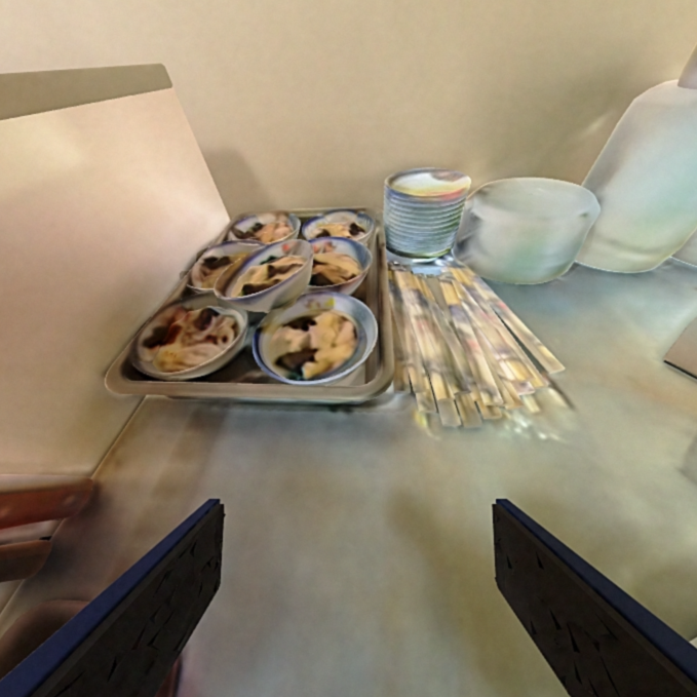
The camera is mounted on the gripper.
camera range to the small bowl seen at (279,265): 11.5 inches.
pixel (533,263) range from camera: 13.2 inches.
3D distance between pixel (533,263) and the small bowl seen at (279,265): 13.8 inches.
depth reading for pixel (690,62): 9.8 inches.
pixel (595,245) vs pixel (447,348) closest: Pixel (447,348).
